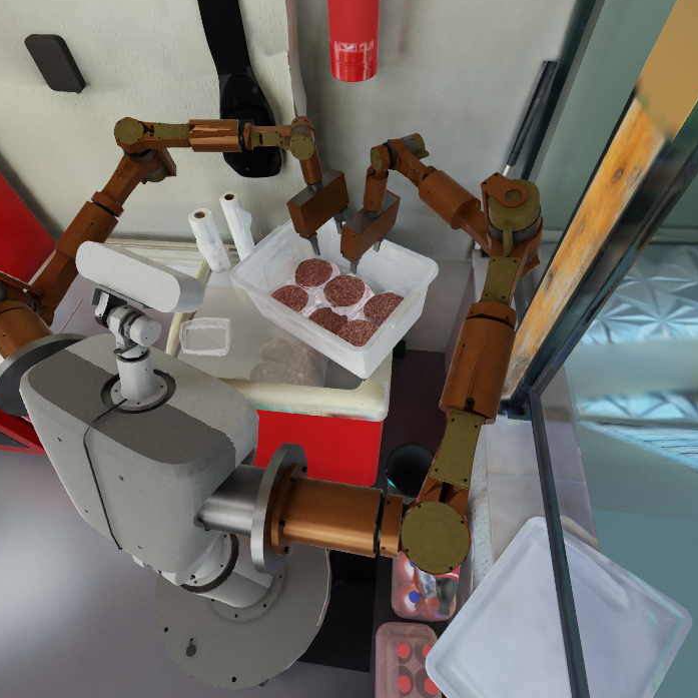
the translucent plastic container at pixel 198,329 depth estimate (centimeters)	125.8
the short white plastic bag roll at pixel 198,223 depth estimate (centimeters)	121.1
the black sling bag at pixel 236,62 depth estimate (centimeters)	99.2
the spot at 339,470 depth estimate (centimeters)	160.9
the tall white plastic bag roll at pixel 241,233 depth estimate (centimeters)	127.5
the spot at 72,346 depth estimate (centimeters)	60.1
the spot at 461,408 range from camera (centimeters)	48.6
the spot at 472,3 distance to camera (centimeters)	96.9
